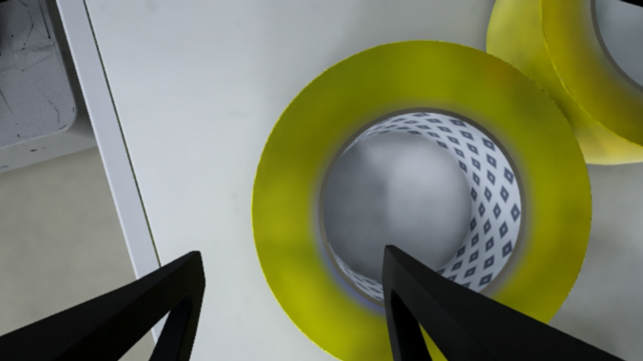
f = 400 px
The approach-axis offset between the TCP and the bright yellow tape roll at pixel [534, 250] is 0.021 metres.
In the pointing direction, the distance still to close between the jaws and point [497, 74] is 0.053 metres.
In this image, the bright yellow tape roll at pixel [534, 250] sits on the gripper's right.
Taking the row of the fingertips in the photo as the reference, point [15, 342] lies below it.
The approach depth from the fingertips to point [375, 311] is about 0.010 metres.
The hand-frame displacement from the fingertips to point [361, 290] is 0.026 metres right, 0.023 metres down and 0.014 metres forward.
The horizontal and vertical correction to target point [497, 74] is 0.078 metres right and 0.051 metres up.
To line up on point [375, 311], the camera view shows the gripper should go down.
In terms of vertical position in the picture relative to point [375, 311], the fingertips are further up.
